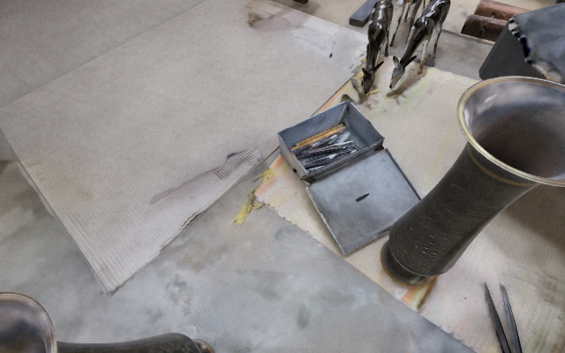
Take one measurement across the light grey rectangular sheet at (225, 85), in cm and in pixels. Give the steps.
Real size ≈ 93.3 cm
Edge pixels: (50, 205), (323, 19)
Apparent size = √((323 - 50)² + (205 - 19)²) = 330 px
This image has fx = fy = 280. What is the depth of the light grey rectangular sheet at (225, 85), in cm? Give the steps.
Distance from the camera = focal length × real size / apparent size = 280 × 93.3 / 330 = 79.2 cm
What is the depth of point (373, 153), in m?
0.561
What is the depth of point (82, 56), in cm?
95.7
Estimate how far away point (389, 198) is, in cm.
53.4
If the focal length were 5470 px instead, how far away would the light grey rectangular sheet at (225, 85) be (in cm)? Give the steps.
Distance from the camera = focal length × real size / apparent size = 5470 × 93.3 / 330 = 1546.5 cm
